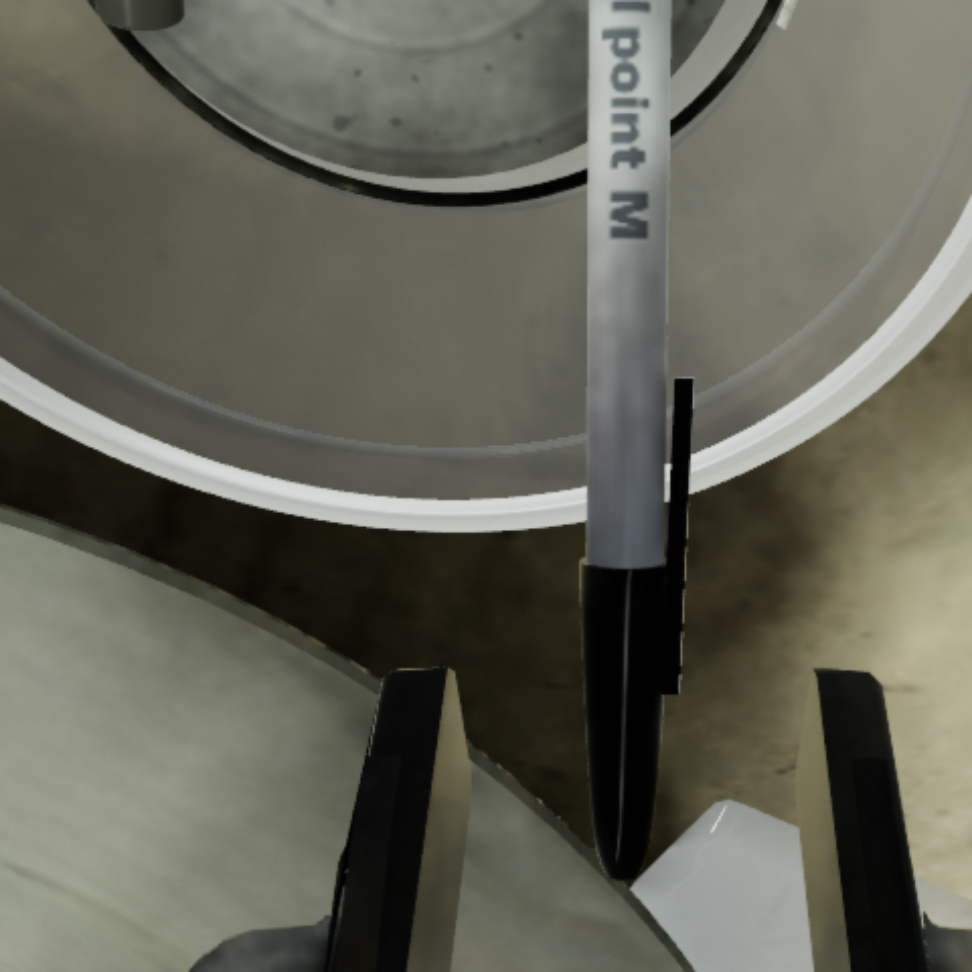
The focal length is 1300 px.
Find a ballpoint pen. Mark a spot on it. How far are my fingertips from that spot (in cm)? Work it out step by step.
Where the fingertips would meet: at (630, 714), depth ≈ 13.5 cm
Ballpoint pen: at (630, 92), depth ≈ 12.9 cm
Forward = object depth - fingertip depth = 12.9 - 13.5 = -0.6 cm
Right of the fingertips ≈ 0.0 cm
Down from the fingertips ≈ -6.3 cm
Straight-line distance = √(forward² + right² + down²) = √((-0.6)² + 0.0² + (-6.3)²) = 6.3 cm
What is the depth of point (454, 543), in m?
0.24
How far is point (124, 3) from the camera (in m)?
0.15
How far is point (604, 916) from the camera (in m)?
0.17
